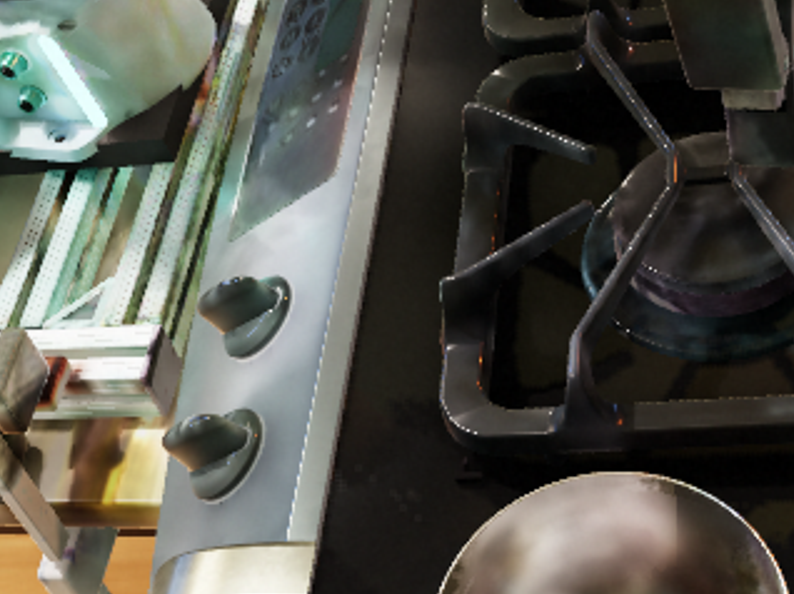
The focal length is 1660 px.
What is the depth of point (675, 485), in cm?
58.8
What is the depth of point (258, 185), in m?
0.902
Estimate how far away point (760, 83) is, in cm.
46.8
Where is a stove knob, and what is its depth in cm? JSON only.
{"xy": [198, 445], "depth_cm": 73.8}
